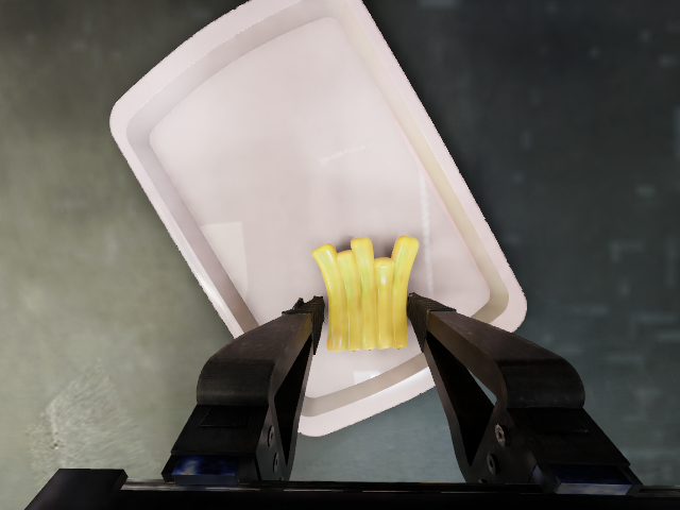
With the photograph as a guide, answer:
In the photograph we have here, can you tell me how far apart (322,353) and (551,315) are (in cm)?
13.4

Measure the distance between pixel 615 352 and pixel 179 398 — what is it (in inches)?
10.20

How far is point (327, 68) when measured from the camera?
0.483 ft

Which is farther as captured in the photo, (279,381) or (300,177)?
(300,177)

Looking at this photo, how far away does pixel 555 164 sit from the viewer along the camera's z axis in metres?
0.150

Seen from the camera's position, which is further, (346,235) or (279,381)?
(346,235)

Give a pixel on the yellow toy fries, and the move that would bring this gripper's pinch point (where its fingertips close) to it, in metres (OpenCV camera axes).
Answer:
[357, 282], offset (-0.005, -0.010, -0.007)

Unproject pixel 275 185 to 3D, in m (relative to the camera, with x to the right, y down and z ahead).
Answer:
(-0.036, -0.039, 0.152)

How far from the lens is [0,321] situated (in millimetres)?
166

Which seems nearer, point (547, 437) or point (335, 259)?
point (547, 437)

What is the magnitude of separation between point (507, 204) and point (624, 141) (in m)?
0.070

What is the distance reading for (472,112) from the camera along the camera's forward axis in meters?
0.149

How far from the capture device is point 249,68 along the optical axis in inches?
5.84

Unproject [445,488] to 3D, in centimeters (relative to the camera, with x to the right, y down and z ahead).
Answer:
(2.2, 4.9, 5.8)

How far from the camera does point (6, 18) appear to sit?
15.4cm

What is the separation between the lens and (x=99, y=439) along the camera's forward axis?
0.169 meters

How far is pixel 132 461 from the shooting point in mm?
170

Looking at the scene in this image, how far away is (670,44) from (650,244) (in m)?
0.107
